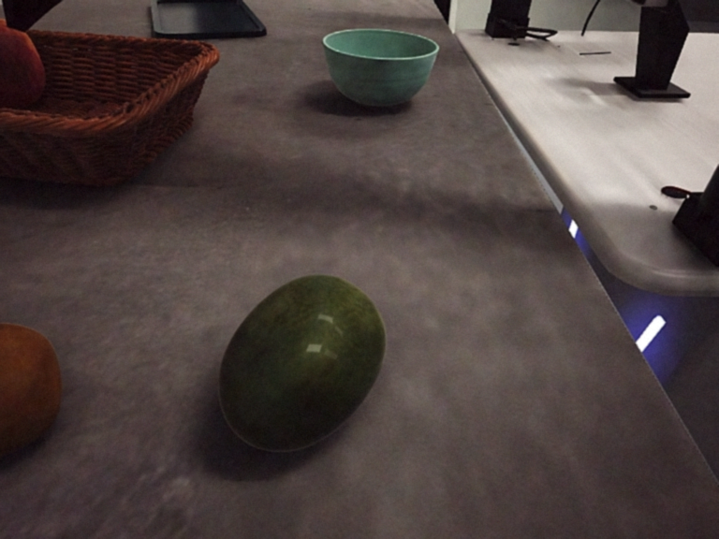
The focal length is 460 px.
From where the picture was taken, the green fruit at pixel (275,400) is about 0.16 m away.
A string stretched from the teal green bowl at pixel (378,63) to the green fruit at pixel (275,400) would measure 0.37 m.
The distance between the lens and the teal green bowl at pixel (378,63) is 0.44 m.
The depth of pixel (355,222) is 0.32 m.
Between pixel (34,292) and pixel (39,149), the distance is 0.12 m.
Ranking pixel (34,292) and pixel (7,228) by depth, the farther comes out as pixel (7,228).
